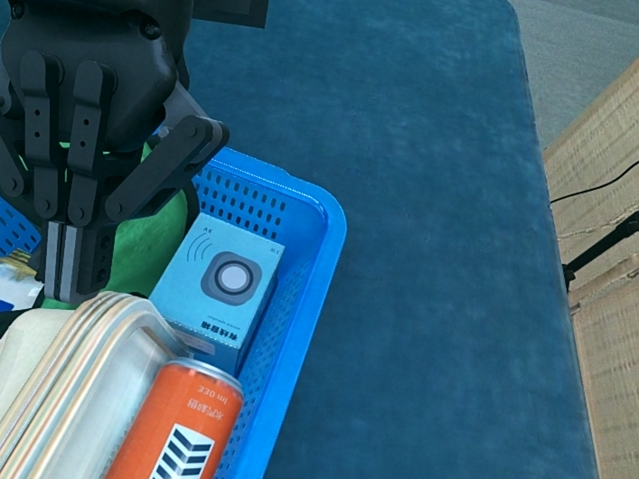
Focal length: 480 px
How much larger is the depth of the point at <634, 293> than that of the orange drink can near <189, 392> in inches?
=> 34.4in.
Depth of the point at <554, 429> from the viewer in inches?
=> 16.3in.
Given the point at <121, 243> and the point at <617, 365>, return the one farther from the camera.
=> The point at <617, 365>.
